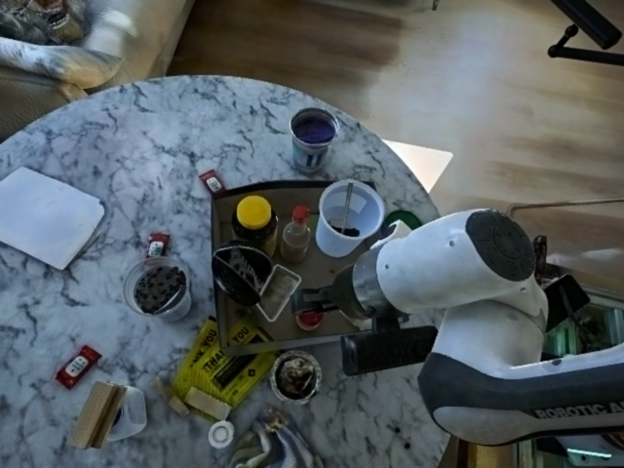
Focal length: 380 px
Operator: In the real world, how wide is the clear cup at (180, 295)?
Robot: 9.8 cm
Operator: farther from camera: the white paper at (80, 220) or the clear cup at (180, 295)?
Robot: the white paper
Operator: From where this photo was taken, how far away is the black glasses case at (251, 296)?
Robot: 61.3 cm
